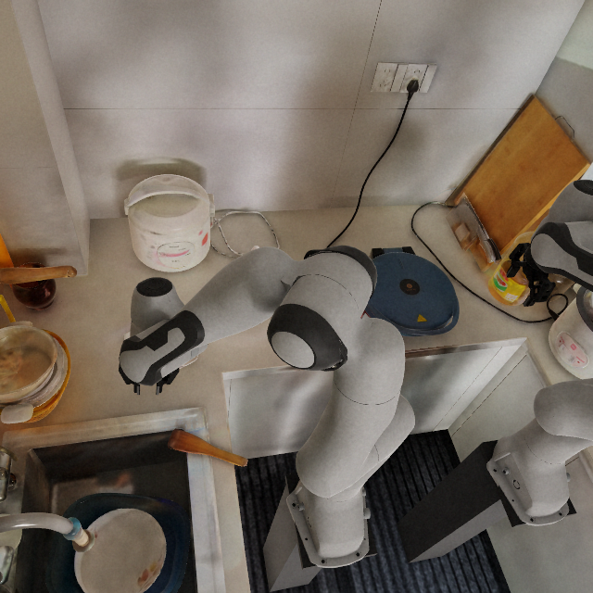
**Along the viewing direction, how far away is the wooden cutting board located at (521,167)?
[A] 0.83 m
[B] 1.65 m**
B

**From this vantage point, how far off is the white rice cooker located at (164,207)?
[A] 2.23 m
[B] 3.42 m
[C] 5.22 m
[D] 1.46 m**
D

**How far back from the lens is the surface at (580,200)?
[A] 0.58 m
[B] 1.05 m**
B

**How far does the surface at (8,202) lie from the point of view of this shot?
[A] 0.92 m
[B] 1.29 m**
B

**Say the depth of the surface at (493,258).
[A] 1.68 m
[B] 7.93 m
[C] 2.82 m
[D] 4.73 m**
A

**How far back from the lens is the surface at (24,520)?
[A] 0.79 m
[B] 1.37 m**
A

